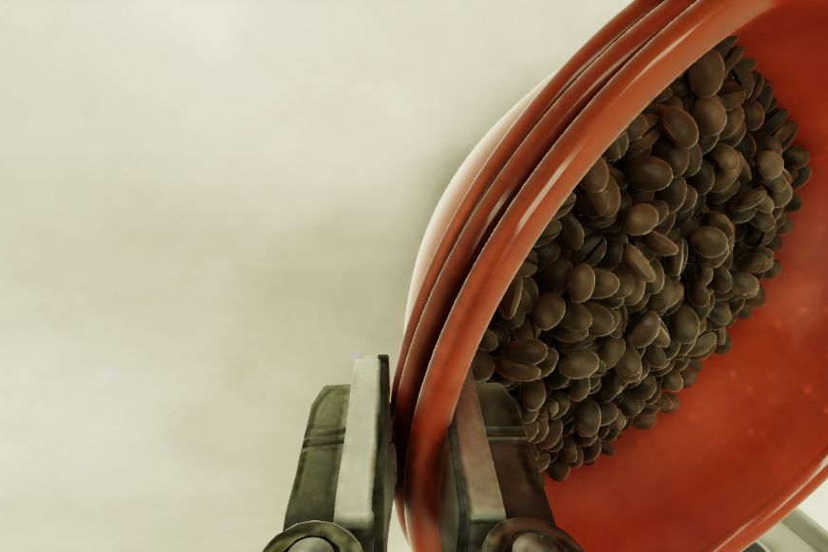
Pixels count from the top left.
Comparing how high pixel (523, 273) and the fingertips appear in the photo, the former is higher.
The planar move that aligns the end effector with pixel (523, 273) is 23 millimetres right and 21 millimetres up.
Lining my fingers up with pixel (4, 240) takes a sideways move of 99 millimetres left.
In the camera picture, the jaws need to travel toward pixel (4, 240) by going up.
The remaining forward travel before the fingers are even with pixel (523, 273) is 11 millimetres.
